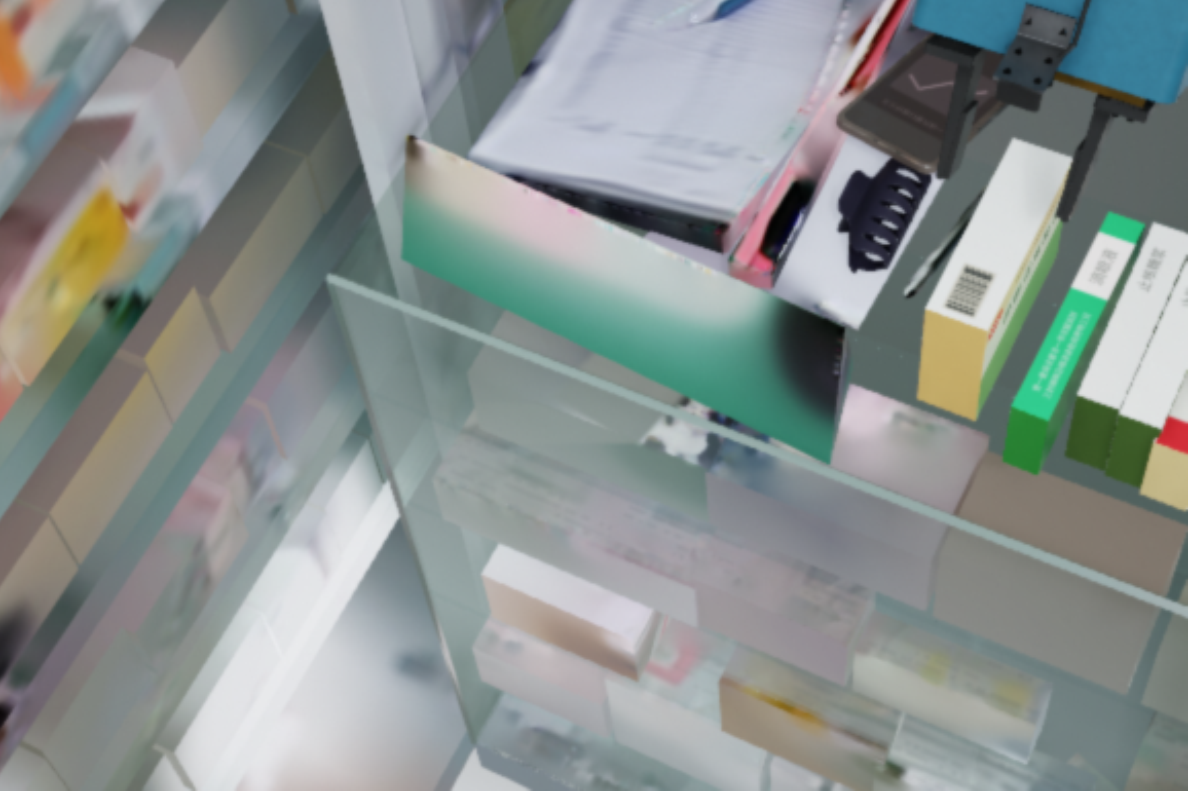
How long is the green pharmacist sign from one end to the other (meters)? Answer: 0.31 m
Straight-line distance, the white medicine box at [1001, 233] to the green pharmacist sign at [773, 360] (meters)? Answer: 0.15 m
